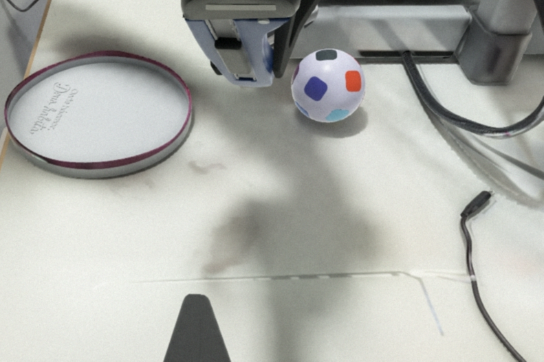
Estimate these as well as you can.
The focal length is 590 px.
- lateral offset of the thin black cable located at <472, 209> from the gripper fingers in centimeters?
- right by 22.4 cm
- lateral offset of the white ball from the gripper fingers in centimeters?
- right by 12.5 cm
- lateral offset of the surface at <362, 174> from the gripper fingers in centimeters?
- right by 14.7 cm
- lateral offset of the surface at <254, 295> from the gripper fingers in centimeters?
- right by 4.3 cm
